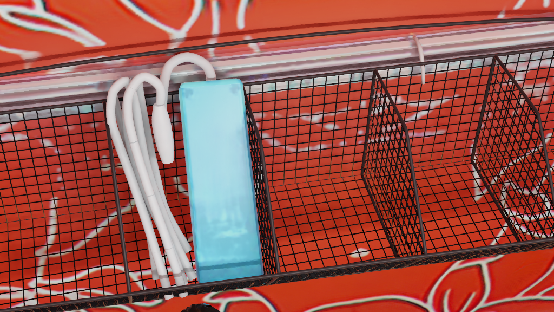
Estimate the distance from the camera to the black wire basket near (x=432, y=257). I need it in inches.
29.2 in

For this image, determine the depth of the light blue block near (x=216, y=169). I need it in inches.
29.6 in

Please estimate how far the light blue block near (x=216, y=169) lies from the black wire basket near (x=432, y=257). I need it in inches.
7.0 in

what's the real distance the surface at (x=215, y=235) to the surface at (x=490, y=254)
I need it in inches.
8.8 in

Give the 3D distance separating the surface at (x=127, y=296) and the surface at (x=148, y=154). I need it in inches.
4.4 in

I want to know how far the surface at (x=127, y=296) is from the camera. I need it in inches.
27.7 in

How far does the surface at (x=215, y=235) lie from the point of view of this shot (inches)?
29.8 in

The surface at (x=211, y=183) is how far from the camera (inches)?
29.7 in

